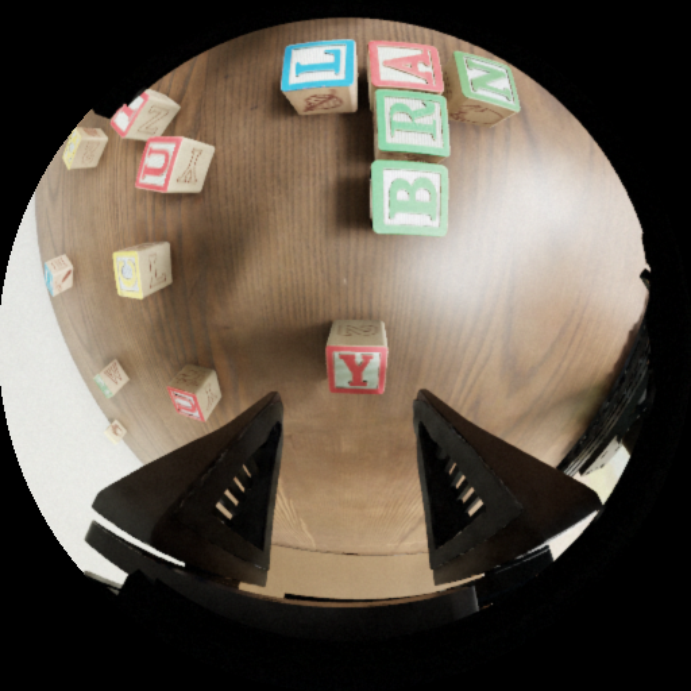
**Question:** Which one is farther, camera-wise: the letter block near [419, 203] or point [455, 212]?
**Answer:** The farther one is point [455, 212].

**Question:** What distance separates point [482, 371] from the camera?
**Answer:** It's 149 mm away.

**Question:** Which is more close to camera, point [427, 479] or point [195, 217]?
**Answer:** The nearer one is point [427, 479].

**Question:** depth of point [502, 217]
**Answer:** Point [502, 217] sits about 99 mm away.

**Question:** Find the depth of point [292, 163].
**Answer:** 96 mm or so.

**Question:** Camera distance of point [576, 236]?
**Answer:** Looks like 92 mm.

